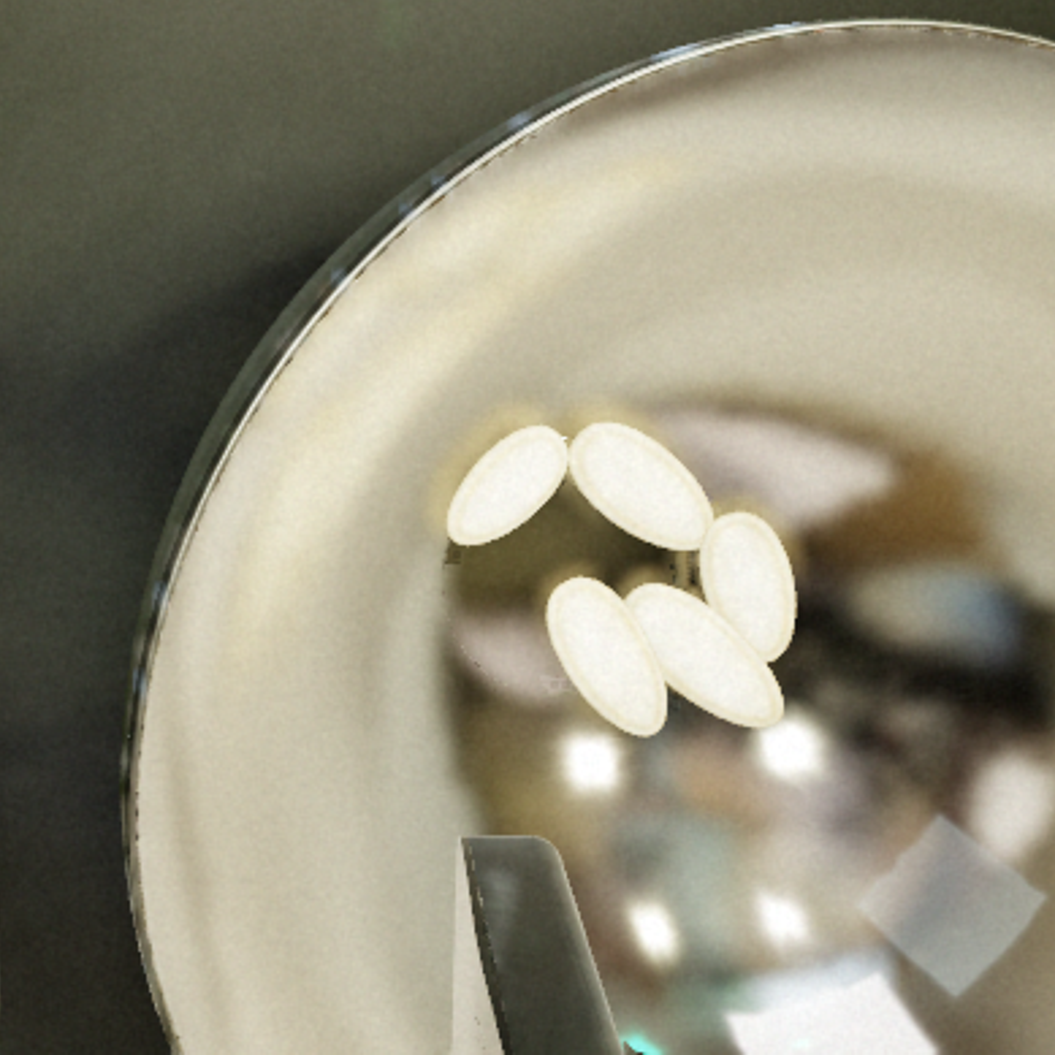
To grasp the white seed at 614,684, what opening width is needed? 1.0 centimetres
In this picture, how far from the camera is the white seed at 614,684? 23.0 centimetres
